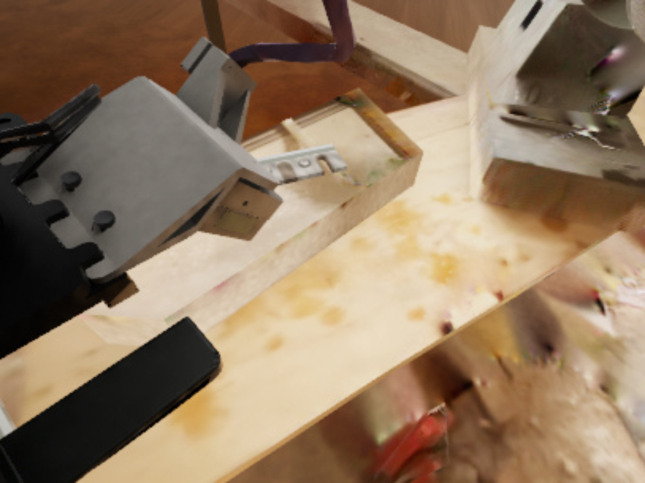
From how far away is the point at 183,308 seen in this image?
0.622 feet

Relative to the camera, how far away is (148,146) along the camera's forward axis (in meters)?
0.121

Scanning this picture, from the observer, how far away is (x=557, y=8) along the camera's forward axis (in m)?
0.249

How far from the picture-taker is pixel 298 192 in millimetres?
244

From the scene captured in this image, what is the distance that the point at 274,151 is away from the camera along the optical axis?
27.0cm

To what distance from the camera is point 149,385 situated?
0.109 meters

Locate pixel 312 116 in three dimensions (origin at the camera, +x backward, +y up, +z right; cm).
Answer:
(-30.1, 10.6, -0.6)

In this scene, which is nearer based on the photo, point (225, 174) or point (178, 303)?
point (225, 174)

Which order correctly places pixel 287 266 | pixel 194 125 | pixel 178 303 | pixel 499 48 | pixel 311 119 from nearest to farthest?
1. pixel 194 125
2. pixel 178 303
3. pixel 287 266
4. pixel 311 119
5. pixel 499 48

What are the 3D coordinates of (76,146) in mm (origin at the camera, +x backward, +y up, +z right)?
(-126, 31, -79)

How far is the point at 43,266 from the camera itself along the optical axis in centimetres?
10.3

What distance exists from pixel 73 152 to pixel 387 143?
21.3 cm

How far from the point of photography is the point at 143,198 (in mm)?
114

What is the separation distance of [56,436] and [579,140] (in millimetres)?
383

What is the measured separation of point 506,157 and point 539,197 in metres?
0.045

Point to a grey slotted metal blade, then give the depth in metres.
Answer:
[290, 173], 0.248 metres

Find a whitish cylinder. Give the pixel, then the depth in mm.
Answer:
[582,40], 255 mm

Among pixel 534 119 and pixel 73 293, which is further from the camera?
pixel 534 119

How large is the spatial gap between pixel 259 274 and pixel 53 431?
0.126 metres
